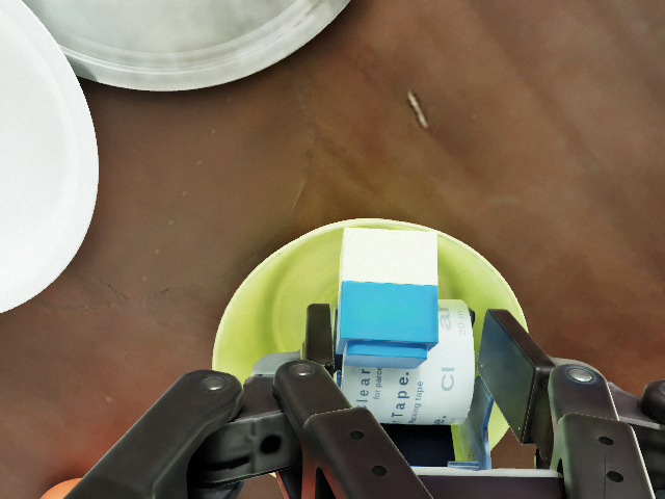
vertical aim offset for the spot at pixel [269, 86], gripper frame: 69 millimeters up
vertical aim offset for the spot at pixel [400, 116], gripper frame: 57 millimeters up
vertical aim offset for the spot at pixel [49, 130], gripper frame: 52 millimeters up
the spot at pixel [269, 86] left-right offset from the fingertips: 45 millimeters left
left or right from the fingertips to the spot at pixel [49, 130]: Left
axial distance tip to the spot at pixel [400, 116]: 80 millimeters
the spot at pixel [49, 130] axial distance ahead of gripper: 77 millimeters
